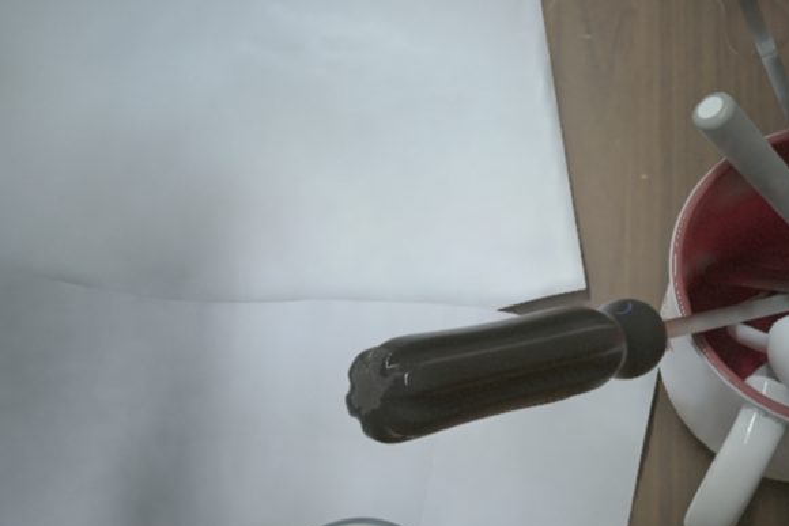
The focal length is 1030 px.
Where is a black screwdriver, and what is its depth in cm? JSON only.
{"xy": [430, 392], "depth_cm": 20.1}
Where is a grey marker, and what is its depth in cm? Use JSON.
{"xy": [752, 151], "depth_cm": 29.3}
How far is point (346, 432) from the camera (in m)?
0.371
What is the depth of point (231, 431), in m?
0.391
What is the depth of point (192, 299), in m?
0.416
